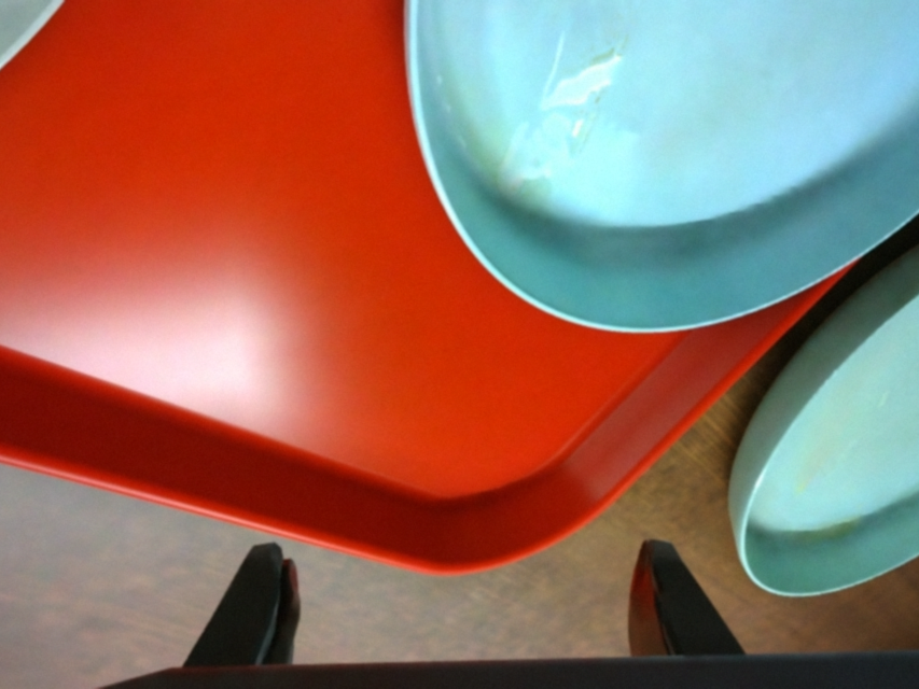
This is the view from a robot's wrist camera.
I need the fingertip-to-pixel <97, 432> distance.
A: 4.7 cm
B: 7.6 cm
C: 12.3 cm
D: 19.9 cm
C: 12.3 cm
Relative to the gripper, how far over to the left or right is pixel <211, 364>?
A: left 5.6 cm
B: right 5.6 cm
A: left 5.6 cm
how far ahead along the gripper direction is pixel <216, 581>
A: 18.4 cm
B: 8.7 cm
B: 8.7 cm
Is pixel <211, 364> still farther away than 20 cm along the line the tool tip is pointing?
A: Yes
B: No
B: No
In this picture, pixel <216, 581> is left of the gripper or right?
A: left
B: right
A: left
